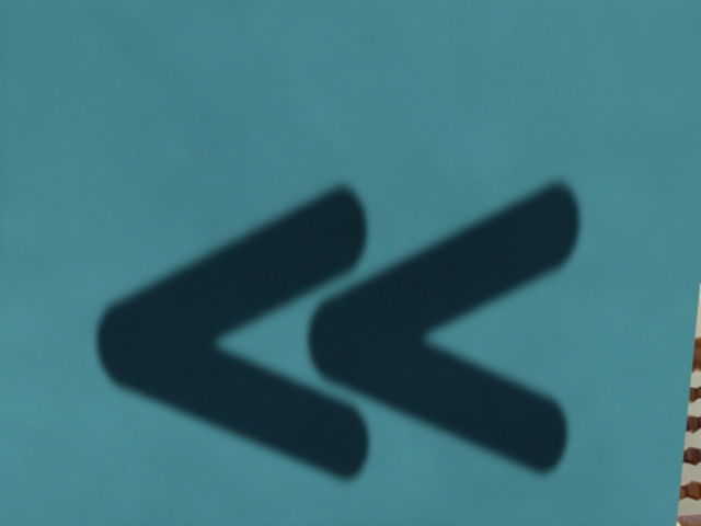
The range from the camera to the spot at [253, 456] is 81 millimetres.
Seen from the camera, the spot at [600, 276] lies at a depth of 78 millimetres.
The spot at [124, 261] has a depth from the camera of 75 millimetres.
